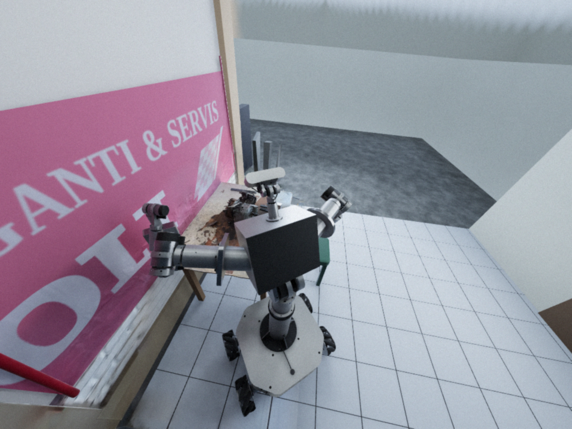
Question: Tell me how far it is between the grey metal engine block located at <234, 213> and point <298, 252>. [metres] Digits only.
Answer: 0.81

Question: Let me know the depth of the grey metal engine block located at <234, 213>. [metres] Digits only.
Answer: 1.41

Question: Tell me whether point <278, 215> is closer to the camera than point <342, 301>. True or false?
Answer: true

